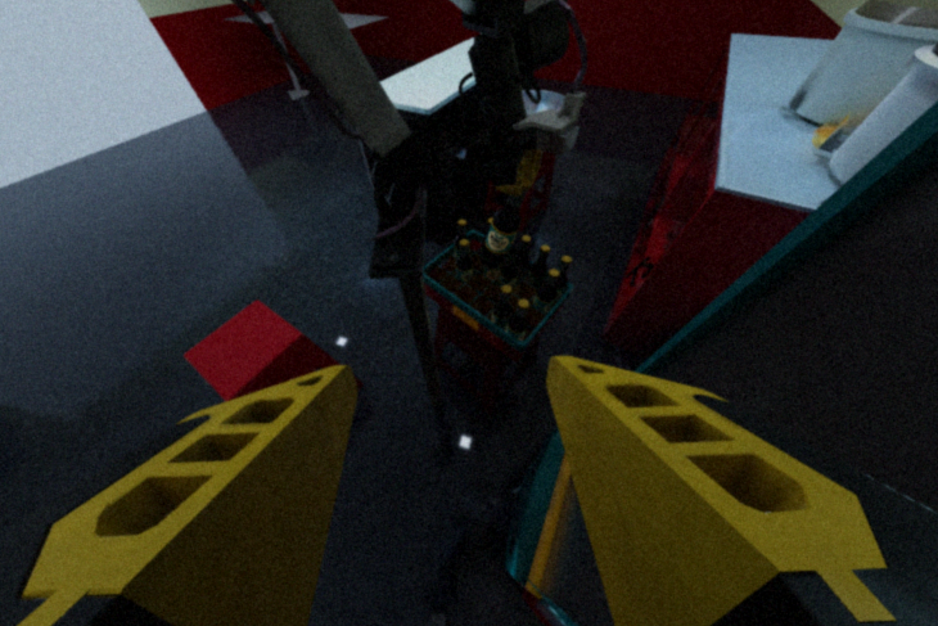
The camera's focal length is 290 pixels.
To face the spot at (382, 90) head-on, the arm should shift in its camera frame up.
Laterally, the spot at (892, 202) lies away from the gripper tips by thirty-seven centimetres to the right.
From the lens, the spot at (382, 90) is about thirty-two centimetres away.
Aligning the TCP with the spot at (760, 277) requires a shift to the right.
The photo places the spot at (892, 202) at a depth of twenty-four centimetres.
The remaining forward travel before the fingers are even with the spot at (760, 277) is twenty-two centimetres.
